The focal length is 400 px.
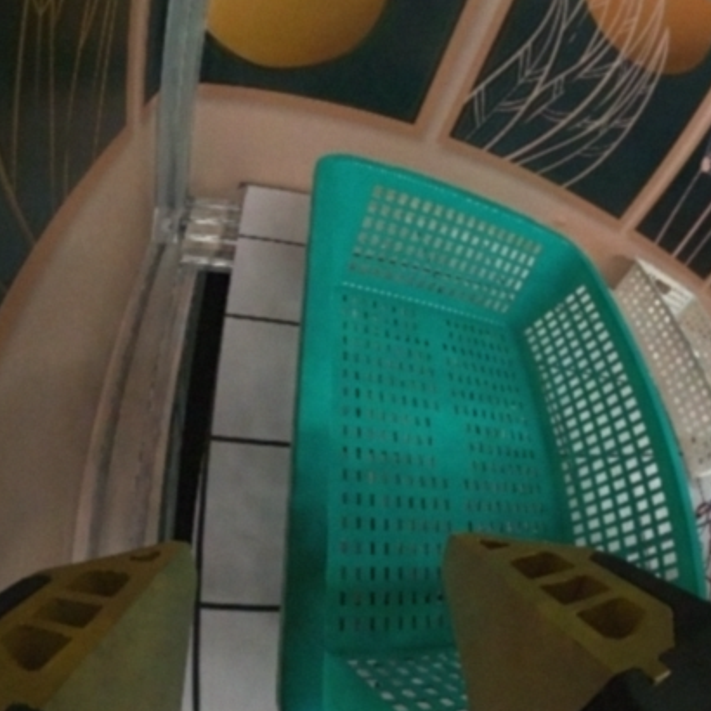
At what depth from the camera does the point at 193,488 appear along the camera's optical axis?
278 millimetres

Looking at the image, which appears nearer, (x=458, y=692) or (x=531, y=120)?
(x=458, y=692)

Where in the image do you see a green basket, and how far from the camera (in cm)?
(309, 684), 8.5 cm

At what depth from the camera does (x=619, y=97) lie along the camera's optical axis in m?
0.333

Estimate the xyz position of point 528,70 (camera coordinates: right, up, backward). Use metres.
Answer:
(0.189, 0.297, -0.318)

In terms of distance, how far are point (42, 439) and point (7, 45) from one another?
0.629ft

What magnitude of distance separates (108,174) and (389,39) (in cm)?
27.5

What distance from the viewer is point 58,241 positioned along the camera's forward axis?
164 mm

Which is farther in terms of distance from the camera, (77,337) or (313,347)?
(77,337)

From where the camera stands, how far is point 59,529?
180 mm

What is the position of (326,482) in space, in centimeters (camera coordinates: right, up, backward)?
(-0.9, -4.1, -12.5)

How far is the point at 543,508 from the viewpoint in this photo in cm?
27.4

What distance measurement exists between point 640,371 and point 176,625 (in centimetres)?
31.7

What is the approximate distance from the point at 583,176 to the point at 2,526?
63.1 centimetres

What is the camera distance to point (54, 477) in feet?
0.586

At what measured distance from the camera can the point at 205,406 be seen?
32.3cm

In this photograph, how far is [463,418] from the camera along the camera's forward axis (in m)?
0.298

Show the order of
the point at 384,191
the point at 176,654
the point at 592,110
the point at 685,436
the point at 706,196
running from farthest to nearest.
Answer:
the point at 706,196, the point at 685,436, the point at 592,110, the point at 384,191, the point at 176,654
